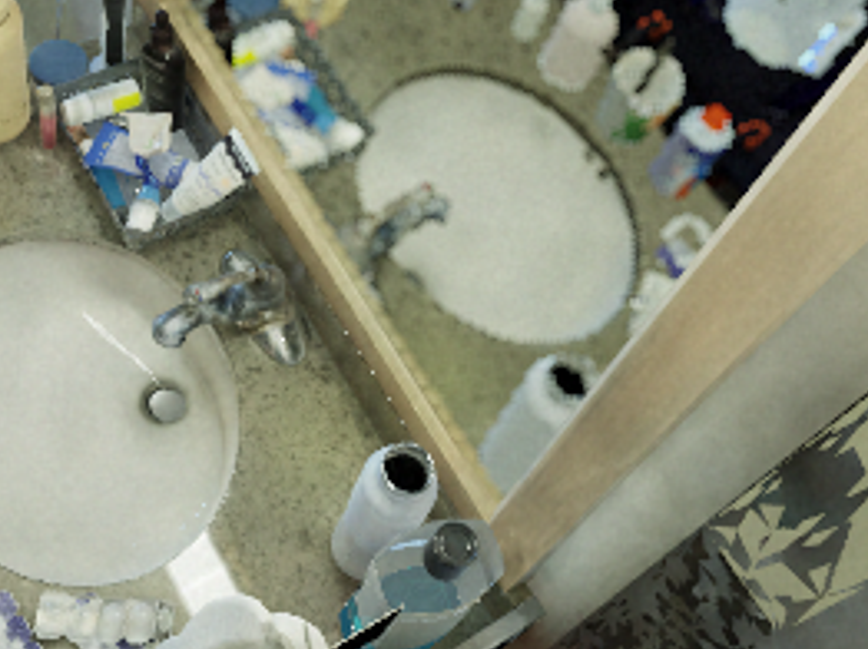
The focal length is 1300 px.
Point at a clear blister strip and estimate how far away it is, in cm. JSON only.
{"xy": [97, 614], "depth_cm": 129.2}
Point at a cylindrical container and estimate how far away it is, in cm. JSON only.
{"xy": [362, 528], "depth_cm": 124.3}
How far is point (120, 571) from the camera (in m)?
1.42
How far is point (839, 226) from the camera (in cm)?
71.3
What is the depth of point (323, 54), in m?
1.25
